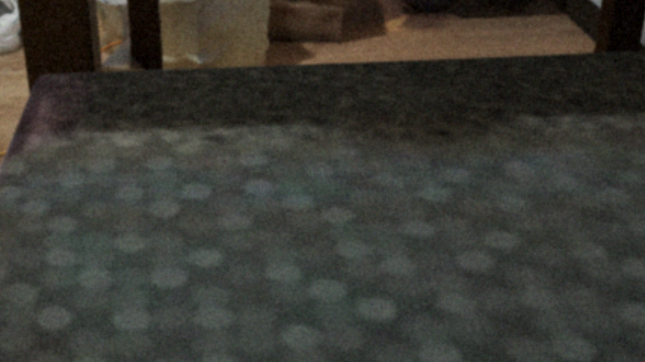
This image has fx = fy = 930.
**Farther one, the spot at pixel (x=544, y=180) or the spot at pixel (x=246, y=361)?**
The spot at pixel (x=544, y=180).

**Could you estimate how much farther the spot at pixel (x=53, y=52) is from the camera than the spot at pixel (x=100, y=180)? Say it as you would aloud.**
One hundred ninety-six millimetres.

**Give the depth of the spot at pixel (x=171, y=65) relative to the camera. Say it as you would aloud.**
One thousand six hundred fifty-two millimetres.

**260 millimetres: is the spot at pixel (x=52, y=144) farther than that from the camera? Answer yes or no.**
Yes.

